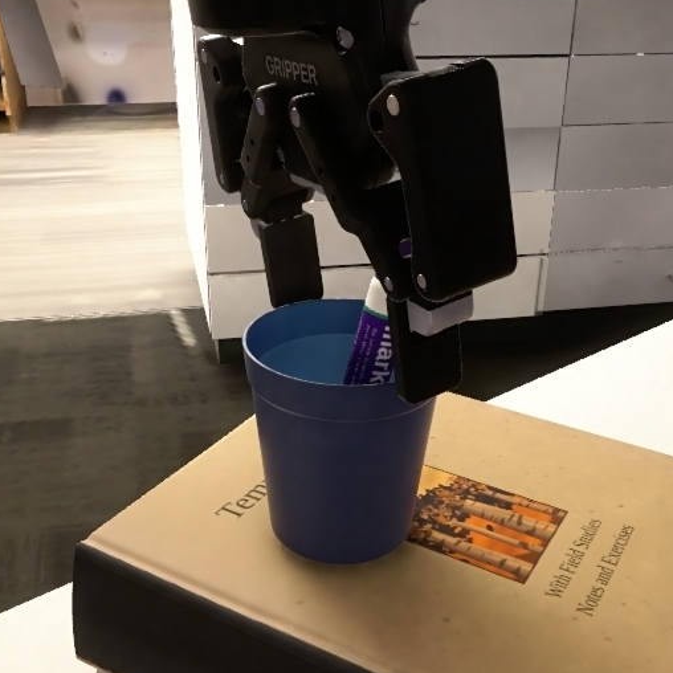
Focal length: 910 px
> Check whether the distance from the camera to the surface at [522, 489] is below 0.18 m. True or false?
False
> Is the blue cup located at [358, 436] less than 0.2 m away from where the picture was taken? True or false?
False
> Where along the depth axis is the surface at [325, 437], counting from the camera (metres)?
0.309 m
> Need depth of the surface at [632, 659] from the camera. (in metres)
0.302 m
